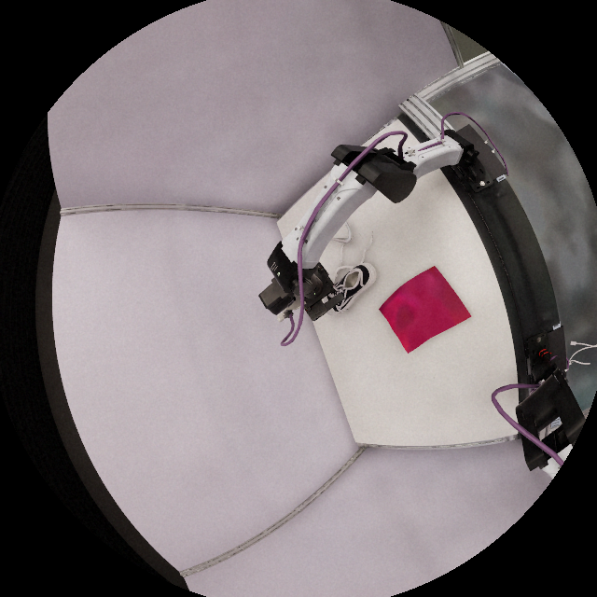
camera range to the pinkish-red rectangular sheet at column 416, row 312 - 22 inches
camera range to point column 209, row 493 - 16 inches
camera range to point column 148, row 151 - 15 inches
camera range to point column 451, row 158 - 12 inches
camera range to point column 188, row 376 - 21 inches
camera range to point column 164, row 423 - 17 inches
